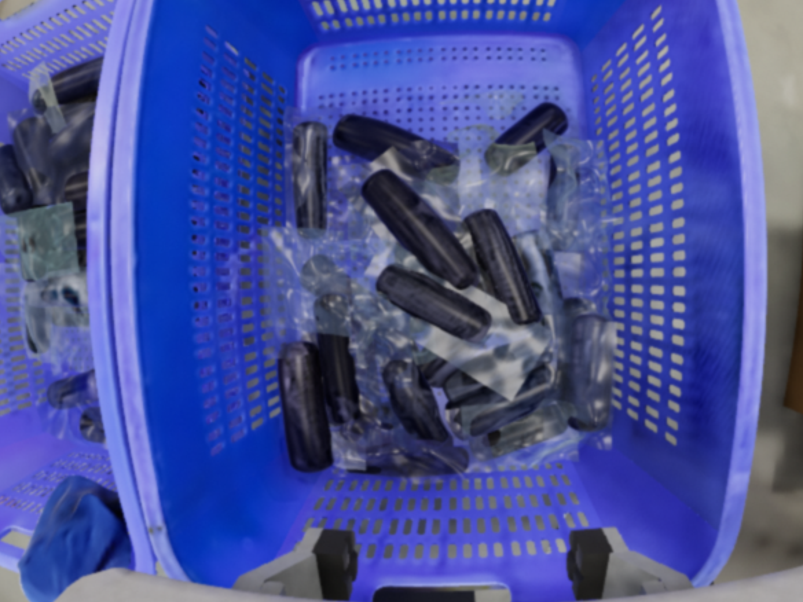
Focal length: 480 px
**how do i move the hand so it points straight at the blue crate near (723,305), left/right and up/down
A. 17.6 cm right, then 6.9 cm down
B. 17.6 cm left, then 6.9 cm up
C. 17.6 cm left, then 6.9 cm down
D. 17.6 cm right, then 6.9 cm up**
D

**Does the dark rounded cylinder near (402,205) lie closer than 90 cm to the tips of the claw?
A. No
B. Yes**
B

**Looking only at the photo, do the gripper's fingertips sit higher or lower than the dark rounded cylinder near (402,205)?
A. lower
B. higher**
A

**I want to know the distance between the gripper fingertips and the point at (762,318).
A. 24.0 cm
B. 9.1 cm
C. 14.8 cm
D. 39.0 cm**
A

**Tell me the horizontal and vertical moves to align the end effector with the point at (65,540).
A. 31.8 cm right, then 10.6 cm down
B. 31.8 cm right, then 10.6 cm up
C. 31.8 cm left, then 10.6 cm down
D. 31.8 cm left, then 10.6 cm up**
C

